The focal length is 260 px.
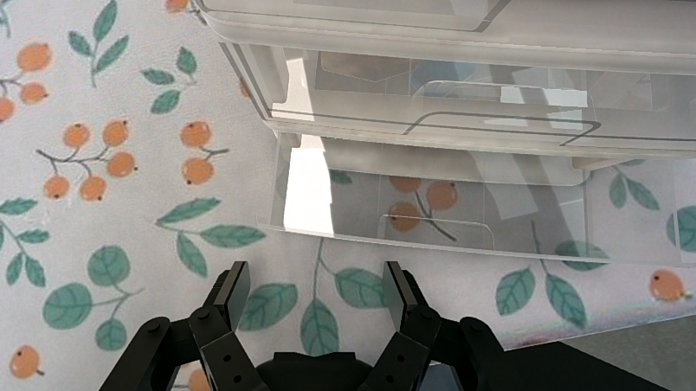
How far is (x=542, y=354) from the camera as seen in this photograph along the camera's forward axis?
414 millimetres

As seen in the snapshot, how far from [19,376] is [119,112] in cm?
20.1

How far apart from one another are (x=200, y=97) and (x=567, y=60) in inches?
8.50

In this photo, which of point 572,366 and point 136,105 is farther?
point 572,366

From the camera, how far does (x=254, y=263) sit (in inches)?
6.90

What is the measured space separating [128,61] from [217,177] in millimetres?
127

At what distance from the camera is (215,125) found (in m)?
0.191

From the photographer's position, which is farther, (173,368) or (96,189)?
(96,189)

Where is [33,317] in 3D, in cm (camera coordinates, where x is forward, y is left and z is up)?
(15.4, 22.8, -8.7)

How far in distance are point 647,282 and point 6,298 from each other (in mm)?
446

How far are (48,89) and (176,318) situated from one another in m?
0.215

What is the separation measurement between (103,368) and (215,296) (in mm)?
126

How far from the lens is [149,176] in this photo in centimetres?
18.0

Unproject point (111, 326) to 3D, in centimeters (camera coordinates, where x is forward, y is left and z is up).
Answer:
(15.8, 16.9, -9.2)

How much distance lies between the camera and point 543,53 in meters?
0.072

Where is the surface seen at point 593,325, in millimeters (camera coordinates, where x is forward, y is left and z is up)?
(189, -155, -86)

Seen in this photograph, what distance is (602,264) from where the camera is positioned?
0.645ft

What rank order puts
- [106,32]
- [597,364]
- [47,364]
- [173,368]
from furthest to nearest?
[597,364] > [106,32] > [47,364] > [173,368]

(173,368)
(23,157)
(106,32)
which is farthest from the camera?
(106,32)

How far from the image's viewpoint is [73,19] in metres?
0.196

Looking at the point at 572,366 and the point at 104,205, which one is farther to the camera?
the point at 572,366

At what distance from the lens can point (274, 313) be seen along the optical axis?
17.0cm

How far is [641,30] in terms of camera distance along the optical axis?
71 mm
